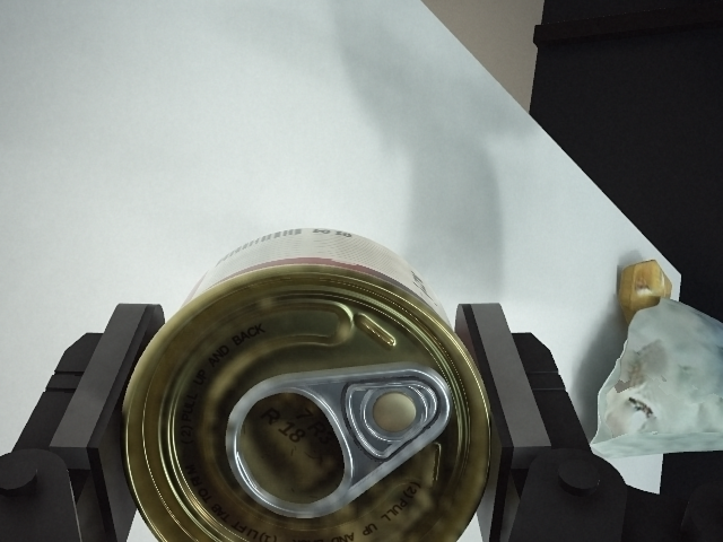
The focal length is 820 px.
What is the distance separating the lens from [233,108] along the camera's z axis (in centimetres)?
37.3

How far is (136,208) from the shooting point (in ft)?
1.076

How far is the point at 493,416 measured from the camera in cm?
11.5

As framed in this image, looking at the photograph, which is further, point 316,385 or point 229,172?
point 229,172

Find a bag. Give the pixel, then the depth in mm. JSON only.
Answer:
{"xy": [713, 369], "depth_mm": 816}

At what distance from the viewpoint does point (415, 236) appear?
1.701 feet

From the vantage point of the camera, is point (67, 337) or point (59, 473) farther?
point (67, 337)

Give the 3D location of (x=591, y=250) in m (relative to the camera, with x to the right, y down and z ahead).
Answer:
(0.224, -0.020, 0.811)

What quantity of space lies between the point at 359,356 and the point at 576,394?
71.6 cm

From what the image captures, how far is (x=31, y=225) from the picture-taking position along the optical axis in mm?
288

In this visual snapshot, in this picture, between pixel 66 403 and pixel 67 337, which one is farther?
pixel 67 337

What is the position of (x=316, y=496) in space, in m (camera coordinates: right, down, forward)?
(-0.007, 0.033, 0.122)

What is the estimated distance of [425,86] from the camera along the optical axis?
1.708 feet

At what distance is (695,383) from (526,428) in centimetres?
74.8

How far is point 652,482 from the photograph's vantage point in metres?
1.058

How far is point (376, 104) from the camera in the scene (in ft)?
1.556

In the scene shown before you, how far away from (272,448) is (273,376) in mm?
11

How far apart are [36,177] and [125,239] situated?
0.152ft
